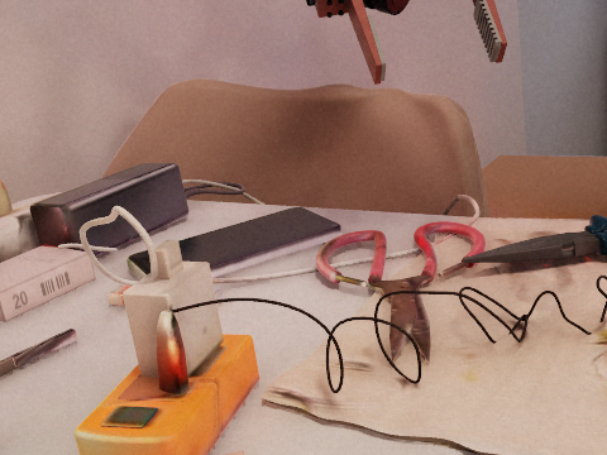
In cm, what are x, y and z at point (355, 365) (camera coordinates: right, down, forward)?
(2.9, 7.7, 46.6)

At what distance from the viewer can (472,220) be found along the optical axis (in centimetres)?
65.5

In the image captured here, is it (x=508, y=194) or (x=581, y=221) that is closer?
(x=581, y=221)

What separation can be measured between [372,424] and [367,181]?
0.554 metres

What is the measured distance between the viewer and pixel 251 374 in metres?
0.461

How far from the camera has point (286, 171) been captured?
1001 millimetres

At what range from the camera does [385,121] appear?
2.991ft

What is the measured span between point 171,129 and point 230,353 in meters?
0.588

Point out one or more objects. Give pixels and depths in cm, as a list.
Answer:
- red handled scissors (320,259): 60.5 cm
- black phone (285,235): 67.2 cm

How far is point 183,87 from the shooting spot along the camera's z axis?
3.252 feet

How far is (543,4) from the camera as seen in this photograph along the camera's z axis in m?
2.395

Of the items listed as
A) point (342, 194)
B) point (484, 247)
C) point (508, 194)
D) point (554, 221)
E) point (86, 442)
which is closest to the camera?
point (86, 442)

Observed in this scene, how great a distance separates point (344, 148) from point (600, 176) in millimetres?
1012

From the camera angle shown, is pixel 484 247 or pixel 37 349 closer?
pixel 37 349

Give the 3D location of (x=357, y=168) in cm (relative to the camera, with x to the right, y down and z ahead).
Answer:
(6.1, -6.6, 95.2)

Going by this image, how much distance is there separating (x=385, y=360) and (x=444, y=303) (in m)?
0.077

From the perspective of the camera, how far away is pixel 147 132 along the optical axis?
3.271 ft

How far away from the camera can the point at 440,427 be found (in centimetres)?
39.8
